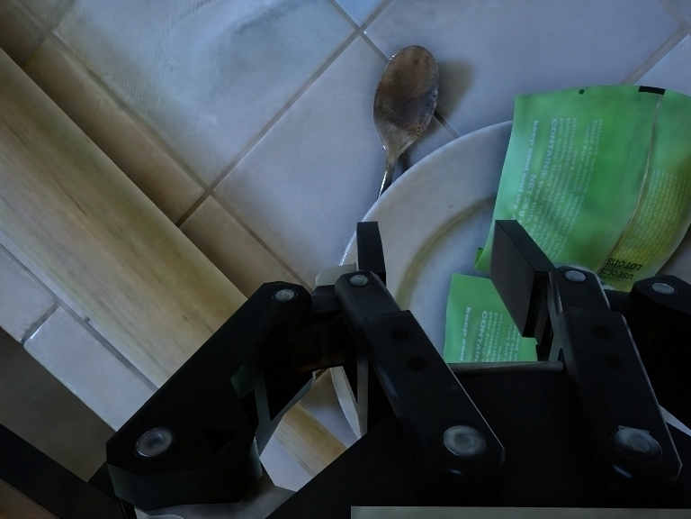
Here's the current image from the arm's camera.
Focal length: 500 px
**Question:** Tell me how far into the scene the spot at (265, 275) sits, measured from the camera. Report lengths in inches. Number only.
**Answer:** 10.7

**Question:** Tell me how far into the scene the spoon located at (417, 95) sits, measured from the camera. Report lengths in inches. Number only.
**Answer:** 9.7

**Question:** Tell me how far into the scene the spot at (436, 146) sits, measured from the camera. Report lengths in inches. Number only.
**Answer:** 10.0

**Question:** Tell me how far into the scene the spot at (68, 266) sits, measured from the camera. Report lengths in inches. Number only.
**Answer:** 8.4

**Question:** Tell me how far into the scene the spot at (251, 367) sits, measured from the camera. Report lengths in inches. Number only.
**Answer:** 4.0

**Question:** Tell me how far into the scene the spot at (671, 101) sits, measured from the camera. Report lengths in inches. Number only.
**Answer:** 8.2

